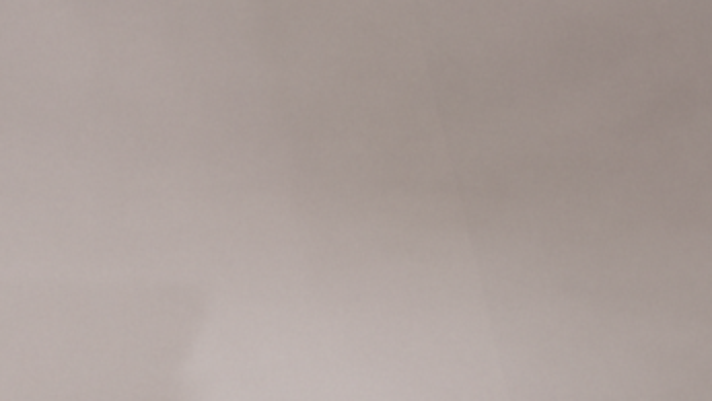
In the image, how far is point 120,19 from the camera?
0.116m

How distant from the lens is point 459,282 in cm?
15.0

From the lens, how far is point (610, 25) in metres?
0.118

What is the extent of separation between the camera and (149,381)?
6.59 inches

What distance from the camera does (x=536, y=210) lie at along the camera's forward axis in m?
0.139

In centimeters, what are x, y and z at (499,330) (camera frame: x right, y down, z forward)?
(1.3, 1.2, 15.8)

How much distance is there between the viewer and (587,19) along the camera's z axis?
0.117 m

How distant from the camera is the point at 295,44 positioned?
0.119 meters

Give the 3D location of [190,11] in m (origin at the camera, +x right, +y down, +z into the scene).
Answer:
(-0.011, -0.013, 0.116)

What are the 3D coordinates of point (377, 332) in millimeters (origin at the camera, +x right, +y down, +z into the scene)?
(2, 12, 158)

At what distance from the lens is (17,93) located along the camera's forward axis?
12.4 centimetres

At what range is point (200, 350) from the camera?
0.529 feet
